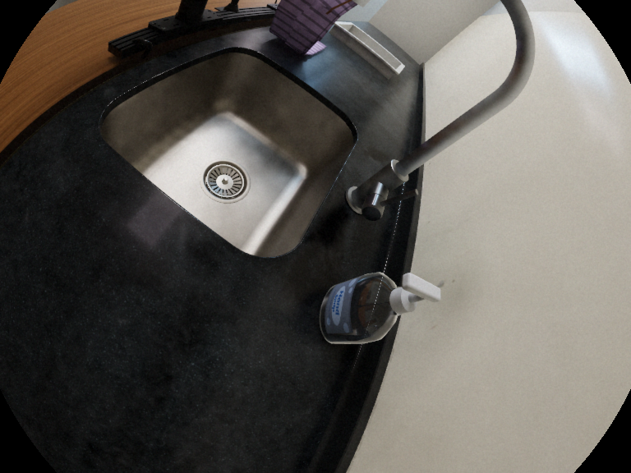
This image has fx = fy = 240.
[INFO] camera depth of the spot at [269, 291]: 0.288 metres
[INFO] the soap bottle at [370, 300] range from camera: 0.241 metres
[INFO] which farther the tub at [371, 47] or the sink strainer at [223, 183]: The tub
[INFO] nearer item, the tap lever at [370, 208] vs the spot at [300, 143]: The tap lever at [370, 208]
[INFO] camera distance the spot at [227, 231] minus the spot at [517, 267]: 0.291 metres
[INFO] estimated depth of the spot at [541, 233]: 0.192 metres
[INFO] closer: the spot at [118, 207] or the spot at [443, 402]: The spot at [443, 402]
